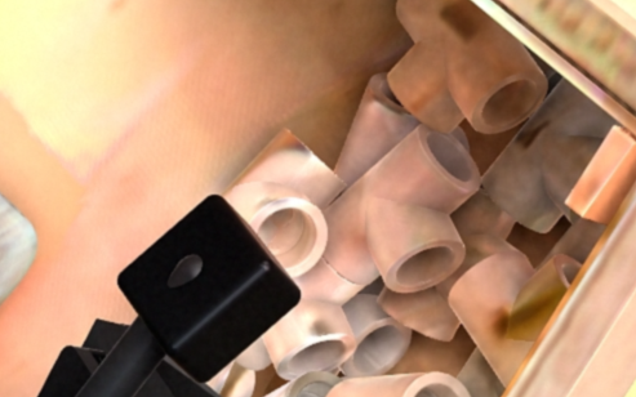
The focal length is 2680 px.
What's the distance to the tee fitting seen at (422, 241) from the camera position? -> 1.009 meters.
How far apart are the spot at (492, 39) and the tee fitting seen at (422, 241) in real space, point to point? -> 0.081 meters.
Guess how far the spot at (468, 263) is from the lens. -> 1.031 meters.
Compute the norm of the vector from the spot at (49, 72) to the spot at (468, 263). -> 0.182 meters.
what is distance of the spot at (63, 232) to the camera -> 1.013 meters.
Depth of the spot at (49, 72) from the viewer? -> 0.965 meters.
